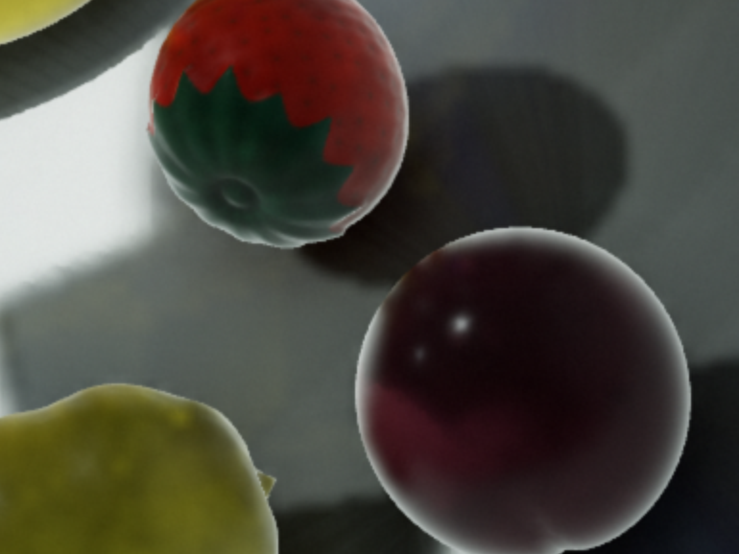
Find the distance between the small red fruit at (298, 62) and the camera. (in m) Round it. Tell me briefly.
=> Maybe 0.64 m.
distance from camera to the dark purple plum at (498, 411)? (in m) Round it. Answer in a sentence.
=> Its depth is about 0.57 m.
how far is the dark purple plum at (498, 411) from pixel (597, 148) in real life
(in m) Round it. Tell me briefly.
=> roughly 0.10 m
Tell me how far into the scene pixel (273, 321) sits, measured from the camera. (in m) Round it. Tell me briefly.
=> Close to 0.66 m.
